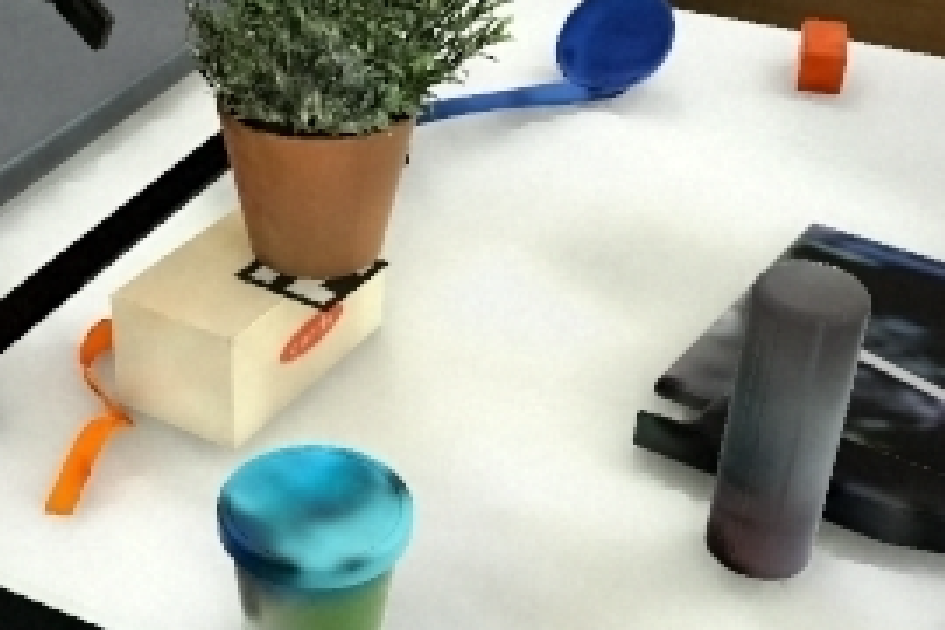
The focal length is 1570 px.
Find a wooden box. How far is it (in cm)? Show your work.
Pixel: (222, 316)
Edge pixels: (184, 245), (307, 388)
Span in the image = sqrt((307 - 184)^2 + (388 - 245)^2) = 189 px
Actual span ≈ 9.1 cm
Depth = focal length * actual span / span in the image = 1570 * 9.1 / 189 = 75.6 cm
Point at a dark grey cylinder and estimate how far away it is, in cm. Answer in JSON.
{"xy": [820, 337], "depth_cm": 58.4}
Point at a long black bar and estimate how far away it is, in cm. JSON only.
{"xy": [880, 502], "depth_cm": 66.0}
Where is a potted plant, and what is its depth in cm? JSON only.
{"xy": [313, 169], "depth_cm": 68.7}
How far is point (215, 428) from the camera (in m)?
0.726
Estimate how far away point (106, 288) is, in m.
0.847
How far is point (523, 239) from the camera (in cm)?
89.1
